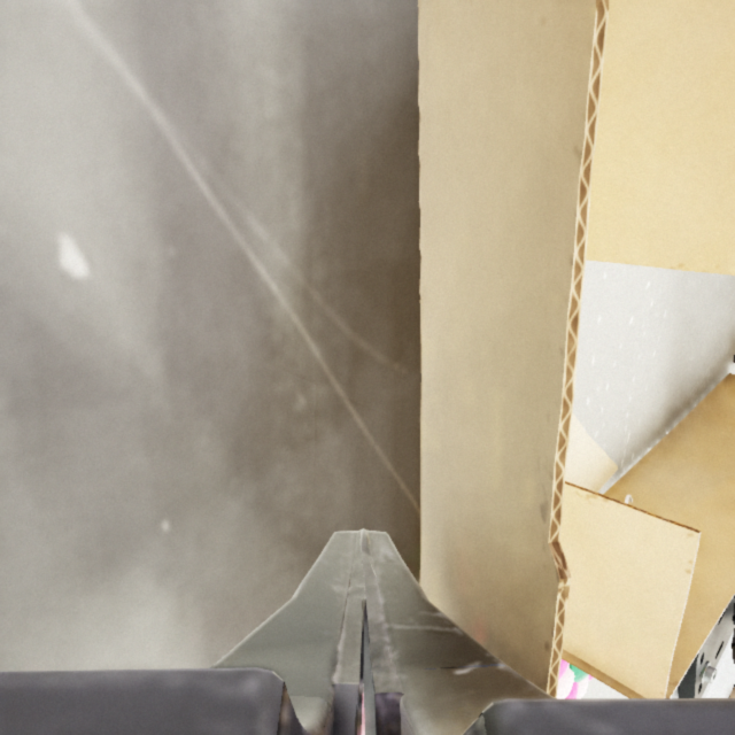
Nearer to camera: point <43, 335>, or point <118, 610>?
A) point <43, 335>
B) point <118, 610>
A
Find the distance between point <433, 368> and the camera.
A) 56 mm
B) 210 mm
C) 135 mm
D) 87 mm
C
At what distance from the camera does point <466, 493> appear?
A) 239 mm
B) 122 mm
B
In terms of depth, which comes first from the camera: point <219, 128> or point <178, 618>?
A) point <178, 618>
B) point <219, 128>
B
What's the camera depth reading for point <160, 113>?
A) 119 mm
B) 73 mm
A
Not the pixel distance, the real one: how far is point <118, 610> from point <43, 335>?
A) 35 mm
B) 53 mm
B
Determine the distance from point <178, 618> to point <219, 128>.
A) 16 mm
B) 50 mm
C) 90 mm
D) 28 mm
C
